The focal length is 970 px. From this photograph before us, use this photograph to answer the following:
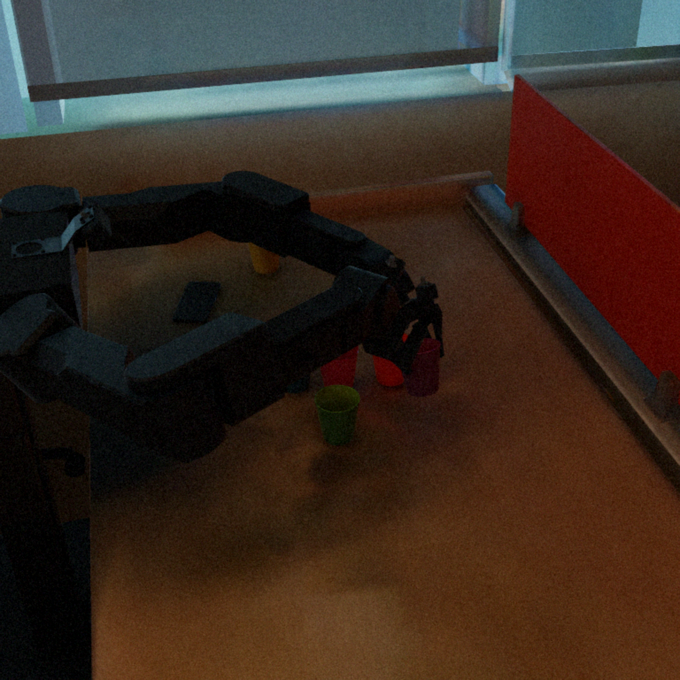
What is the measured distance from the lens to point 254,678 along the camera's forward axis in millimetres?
1258

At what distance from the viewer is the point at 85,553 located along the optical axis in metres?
2.102

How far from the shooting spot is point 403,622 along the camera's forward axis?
4.357 feet

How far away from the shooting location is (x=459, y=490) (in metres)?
1.546

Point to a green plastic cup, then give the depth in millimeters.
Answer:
(345, 407), 1666 millimeters

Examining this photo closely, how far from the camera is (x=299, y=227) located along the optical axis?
66.06 inches

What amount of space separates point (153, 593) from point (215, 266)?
0.962m

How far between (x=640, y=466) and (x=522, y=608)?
377 millimetres

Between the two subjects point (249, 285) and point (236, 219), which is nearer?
point (236, 219)

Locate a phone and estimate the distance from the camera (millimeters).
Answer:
(196, 295), 2064 millimeters

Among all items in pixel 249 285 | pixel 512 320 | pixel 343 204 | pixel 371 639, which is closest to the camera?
pixel 371 639

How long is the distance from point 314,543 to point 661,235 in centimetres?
74.1

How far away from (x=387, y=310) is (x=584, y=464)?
52.6cm

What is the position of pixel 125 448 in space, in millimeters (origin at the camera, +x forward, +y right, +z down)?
(1656, -367, 186)

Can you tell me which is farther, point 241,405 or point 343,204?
point 343,204

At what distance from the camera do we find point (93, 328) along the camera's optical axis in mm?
1978

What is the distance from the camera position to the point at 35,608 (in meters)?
1.799

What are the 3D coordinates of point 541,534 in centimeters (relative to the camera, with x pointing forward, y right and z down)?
(146.0, 30.4, 29.3)

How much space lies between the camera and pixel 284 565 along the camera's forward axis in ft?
4.663
